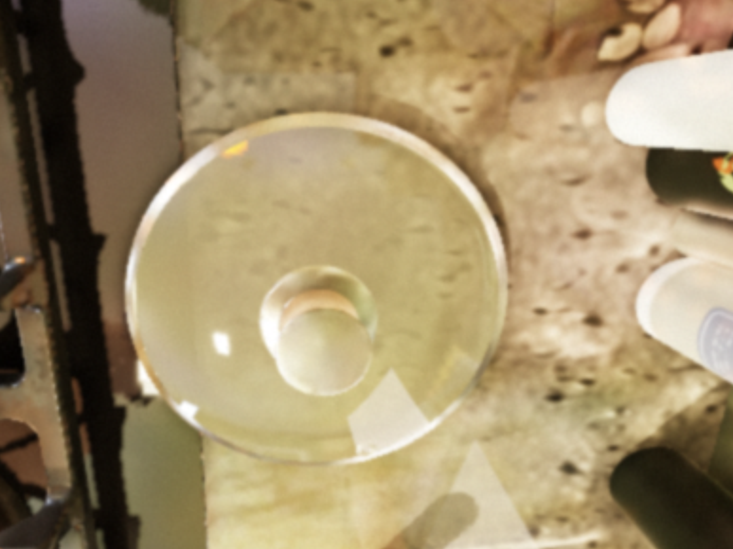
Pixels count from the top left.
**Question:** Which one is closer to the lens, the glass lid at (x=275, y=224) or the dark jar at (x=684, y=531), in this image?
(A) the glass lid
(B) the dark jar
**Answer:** (A) the glass lid

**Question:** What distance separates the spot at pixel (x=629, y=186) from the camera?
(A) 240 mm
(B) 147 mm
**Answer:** (A) 240 mm

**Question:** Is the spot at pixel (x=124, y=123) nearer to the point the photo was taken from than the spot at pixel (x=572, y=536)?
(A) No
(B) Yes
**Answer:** (B) Yes

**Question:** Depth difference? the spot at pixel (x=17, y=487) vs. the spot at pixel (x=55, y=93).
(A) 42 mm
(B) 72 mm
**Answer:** (B) 72 mm

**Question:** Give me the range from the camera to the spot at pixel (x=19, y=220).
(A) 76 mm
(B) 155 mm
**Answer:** (B) 155 mm

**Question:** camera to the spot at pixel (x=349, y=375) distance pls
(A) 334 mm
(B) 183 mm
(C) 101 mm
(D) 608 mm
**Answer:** (B) 183 mm

